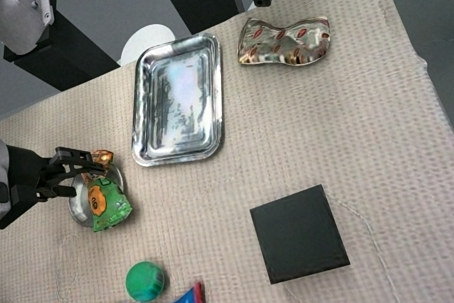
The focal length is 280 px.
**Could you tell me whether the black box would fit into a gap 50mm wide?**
No

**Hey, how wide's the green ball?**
65mm

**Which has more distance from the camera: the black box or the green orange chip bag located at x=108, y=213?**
The green orange chip bag

